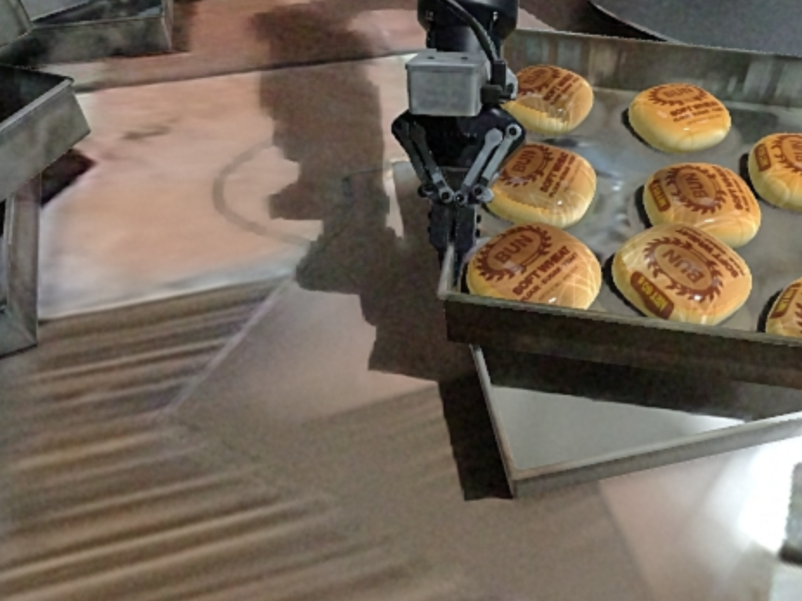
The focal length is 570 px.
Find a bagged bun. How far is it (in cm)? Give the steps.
Location: (686, 265)
Endpoints: (639, 233), (723, 318)
Size in the image = √((723 − 639)² + (318 − 233)²) = 120 px
Real size ≈ 9.1 cm
Distance from the camera = focal length × real size ÷ size in the image = 570 × 9.1 ÷ 120 = 43.2 cm
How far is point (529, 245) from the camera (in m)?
0.435
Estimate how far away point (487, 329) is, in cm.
39.7
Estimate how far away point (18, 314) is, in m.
0.473
